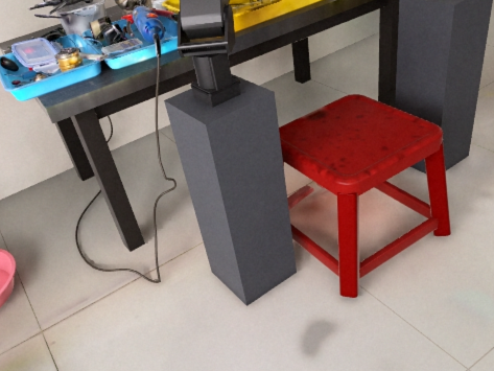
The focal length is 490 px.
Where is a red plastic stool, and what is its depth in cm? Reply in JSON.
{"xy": [360, 139], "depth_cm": 97.5}
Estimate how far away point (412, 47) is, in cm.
113.5
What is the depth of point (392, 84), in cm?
144.6
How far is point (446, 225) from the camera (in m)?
1.074
